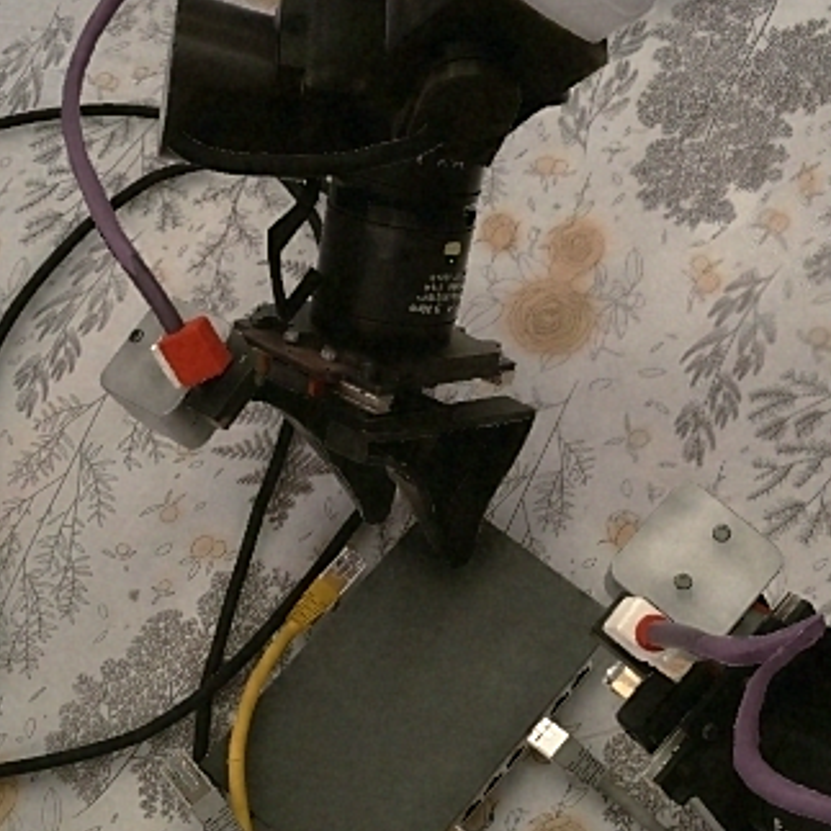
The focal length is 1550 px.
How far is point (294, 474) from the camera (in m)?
0.72
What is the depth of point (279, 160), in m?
0.52
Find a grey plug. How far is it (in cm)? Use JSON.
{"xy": [194, 788], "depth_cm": 61.6}
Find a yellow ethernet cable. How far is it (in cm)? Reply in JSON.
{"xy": [235, 783], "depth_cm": 62.7}
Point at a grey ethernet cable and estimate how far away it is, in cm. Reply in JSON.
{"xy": [613, 788], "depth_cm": 63.4}
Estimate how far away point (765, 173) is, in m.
0.77
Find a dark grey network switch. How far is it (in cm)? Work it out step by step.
Pixel: (469, 662)
Edges: (321, 626), (506, 778)
Size in the image = sqrt((506 - 321)^2 + (778 - 626)^2) = 239 px
Actual size: about 10.2 cm
Distance = focal length * actual size / size in the image = 1550 * 10.2 / 239 = 66.2 cm
